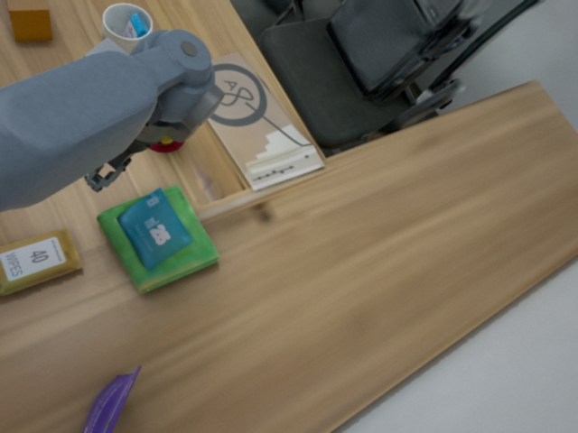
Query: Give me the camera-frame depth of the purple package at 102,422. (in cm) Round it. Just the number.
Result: 63
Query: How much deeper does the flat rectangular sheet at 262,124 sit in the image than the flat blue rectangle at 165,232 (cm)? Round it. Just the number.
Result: 20
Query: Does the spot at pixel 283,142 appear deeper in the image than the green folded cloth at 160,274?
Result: yes
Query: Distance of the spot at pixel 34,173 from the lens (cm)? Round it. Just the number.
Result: 37
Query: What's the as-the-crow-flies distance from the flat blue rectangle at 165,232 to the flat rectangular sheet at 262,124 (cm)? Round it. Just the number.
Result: 34
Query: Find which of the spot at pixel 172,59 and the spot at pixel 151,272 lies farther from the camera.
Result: spot at pixel 151,272
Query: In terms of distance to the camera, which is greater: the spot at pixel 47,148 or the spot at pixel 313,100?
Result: spot at pixel 313,100
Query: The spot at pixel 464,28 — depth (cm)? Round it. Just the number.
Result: 145
